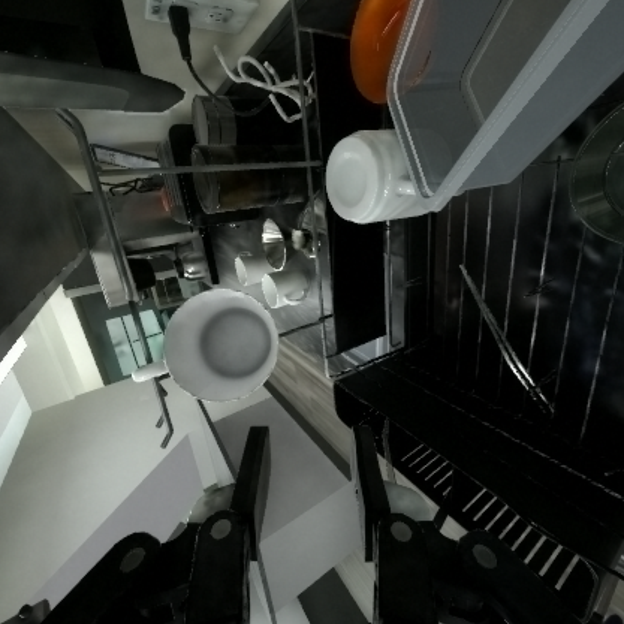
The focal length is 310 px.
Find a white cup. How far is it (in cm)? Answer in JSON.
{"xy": [216, 335], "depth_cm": 26.6}
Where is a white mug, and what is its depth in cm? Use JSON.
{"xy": [286, 280], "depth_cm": 66.5}
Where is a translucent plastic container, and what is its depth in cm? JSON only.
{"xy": [593, 6], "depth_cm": 10.7}
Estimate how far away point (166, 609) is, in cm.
7.7
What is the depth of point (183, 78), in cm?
53.6
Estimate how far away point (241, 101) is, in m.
0.53
